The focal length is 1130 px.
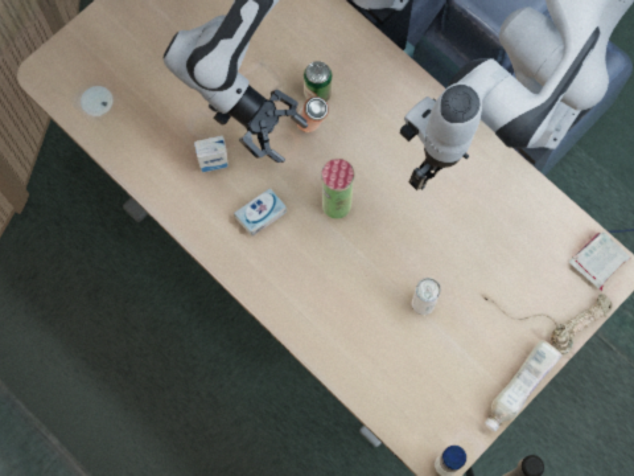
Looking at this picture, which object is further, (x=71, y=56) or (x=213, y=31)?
(x=71, y=56)

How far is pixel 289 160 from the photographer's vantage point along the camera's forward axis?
8.594ft

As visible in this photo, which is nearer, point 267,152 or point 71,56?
point 267,152

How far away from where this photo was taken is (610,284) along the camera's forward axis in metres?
2.530

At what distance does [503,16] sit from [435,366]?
86.0 cm

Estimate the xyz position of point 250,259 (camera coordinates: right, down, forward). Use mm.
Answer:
(-151, 49, 2552)

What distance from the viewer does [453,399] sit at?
2459 millimetres

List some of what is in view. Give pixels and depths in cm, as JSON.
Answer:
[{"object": "cream bottle", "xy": [542, 349], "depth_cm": 243.1}, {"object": "green beer can", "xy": [313, 74], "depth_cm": 255.8}, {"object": "green chip canister", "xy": [330, 198], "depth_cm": 245.2}]

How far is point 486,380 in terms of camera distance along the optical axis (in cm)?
247.1

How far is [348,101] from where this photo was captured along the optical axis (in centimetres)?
266.1

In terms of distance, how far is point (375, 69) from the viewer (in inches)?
105.68

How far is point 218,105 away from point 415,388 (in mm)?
745

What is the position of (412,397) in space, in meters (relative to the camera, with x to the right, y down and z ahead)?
(0.209, 0.348, 2.461)

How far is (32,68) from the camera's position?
269.0 centimetres

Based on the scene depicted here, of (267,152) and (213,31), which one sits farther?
(267,152)

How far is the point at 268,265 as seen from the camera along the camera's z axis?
8.360 feet

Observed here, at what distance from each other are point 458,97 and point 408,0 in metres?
0.834

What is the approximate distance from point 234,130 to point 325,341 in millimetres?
545
